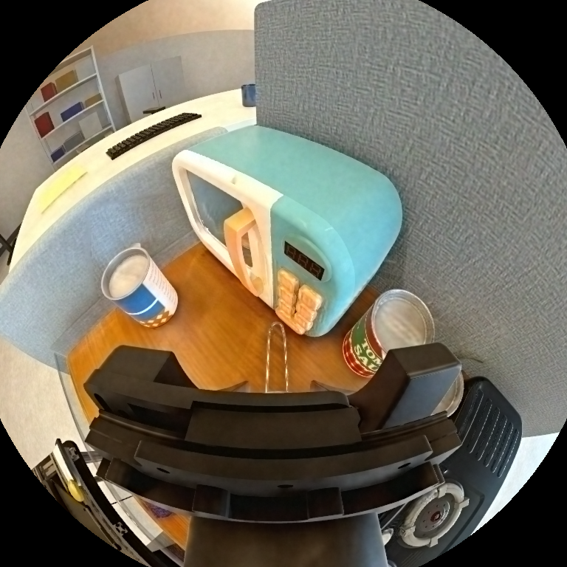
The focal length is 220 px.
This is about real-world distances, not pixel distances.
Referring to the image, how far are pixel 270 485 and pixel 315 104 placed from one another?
250 millimetres

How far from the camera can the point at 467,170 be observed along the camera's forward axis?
10.5 cm

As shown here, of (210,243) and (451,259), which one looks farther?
(210,243)

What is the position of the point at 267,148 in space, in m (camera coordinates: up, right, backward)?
(0.116, -0.014, -0.160)

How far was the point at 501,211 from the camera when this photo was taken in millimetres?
99

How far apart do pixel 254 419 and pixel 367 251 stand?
121 mm

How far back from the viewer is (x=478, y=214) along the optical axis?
11.9 cm

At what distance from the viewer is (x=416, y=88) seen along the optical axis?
0.090 m

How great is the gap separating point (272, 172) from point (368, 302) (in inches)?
7.72

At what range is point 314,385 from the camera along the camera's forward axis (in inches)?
5.05

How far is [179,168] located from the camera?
0.183 meters

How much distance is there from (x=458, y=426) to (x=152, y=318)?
35.7 centimetres

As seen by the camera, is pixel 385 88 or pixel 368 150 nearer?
pixel 385 88

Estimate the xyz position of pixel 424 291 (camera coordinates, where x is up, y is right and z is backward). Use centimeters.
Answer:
(-0.9, 16.2, -21.2)

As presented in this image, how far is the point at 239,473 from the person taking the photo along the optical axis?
2.1 centimetres

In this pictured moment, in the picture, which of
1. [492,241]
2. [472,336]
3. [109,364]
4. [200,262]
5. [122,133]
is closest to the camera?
[109,364]

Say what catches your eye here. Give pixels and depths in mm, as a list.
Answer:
- silver metal pan (267, 356): 196 mm
- computer keyboard (143, 133): 513 mm

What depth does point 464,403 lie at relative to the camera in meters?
0.148
